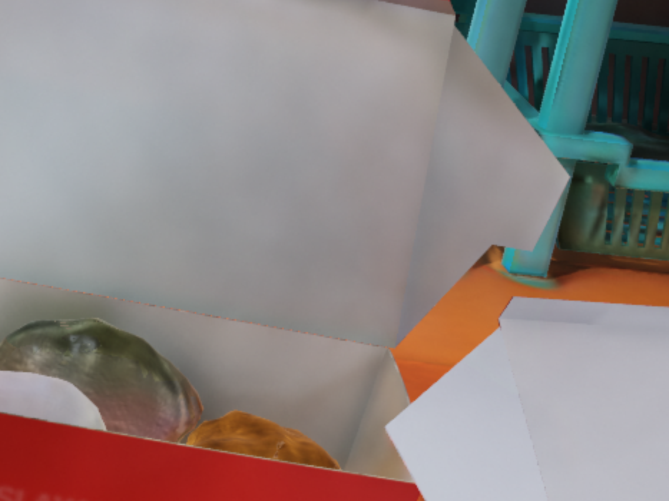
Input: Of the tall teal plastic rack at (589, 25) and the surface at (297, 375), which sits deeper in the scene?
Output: the tall teal plastic rack at (589, 25)
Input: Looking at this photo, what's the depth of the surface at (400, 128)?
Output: about 1.23 metres
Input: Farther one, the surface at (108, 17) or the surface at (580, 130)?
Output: the surface at (580, 130)
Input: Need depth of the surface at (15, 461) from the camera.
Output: about 1.12 metres
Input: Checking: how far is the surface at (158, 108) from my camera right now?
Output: about 1.22 metres
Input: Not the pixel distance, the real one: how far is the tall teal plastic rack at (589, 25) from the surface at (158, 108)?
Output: about 0.31 metres
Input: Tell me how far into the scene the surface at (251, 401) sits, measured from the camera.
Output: about 1.24 metres
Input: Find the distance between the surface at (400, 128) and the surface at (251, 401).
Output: about 0.10 metres
